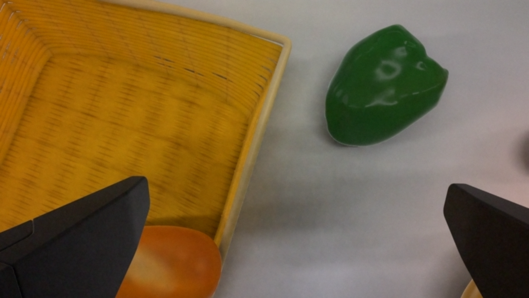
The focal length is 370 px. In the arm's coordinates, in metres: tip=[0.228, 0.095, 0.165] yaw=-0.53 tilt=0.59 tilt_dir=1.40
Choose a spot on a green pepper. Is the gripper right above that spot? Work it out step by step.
Green pepper: at (369, 110)
Where the gripper would land: (335, 202)
Offset right in the picture ≈ 0.028 m
Offset up in the picture ≈ 0.065 m
Picture right, in the arm's axes = (cos(yaw), sin(yaw)) = (cos(-0.53), sin(-0.53)) = (0.863, -0.506)
Picture up, in the arm's axes = (-sin(yaw), cos(yaw)) = (0.506, 0.863)
Move = offset right × picture right + offset up × picture up = 0.028 × (0.863, -0.506) + 0.065 × (0.506, 0.863) = (0.057, 0.042) m
Target = tip + move = (0.228, 0.095) + (0.057, 0.042) = (0.285, 0.137) m
Distance to move = √(0.057² + 0.042²) = 0.071 m
Lined up (within 0.02 m)? 0.071 ≥ 0.02, so no
